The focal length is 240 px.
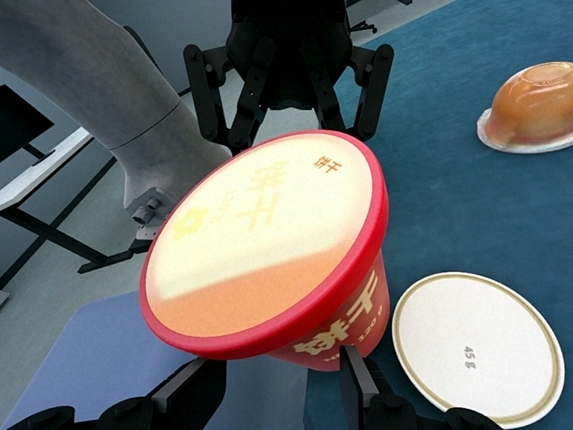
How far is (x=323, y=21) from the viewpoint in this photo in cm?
15.3

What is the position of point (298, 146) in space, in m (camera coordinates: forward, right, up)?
(0.131, 0.007, 0.037)

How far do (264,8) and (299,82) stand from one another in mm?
46

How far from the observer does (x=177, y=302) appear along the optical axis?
9.5 cm

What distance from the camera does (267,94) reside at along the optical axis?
0.163 metres

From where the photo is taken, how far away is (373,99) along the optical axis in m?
0.157

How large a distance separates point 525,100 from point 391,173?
0.128 m

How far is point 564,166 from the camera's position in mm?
191

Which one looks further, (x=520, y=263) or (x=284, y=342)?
(x=520, y=263)

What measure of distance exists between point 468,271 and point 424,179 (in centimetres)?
11.1

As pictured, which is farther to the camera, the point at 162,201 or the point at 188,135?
the point at 162,201

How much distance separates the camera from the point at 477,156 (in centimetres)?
23.8

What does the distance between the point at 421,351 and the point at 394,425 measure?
0.089 metres

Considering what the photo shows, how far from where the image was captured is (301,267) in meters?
0.079

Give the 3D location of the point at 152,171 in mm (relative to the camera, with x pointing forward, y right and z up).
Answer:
(317, -165, 54)

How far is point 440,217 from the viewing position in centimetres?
21.6

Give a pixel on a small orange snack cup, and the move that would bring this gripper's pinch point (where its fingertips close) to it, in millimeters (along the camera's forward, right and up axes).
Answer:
(520, 117), offset (96, 214, 157)

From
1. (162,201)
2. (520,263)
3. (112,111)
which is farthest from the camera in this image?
(162,201)
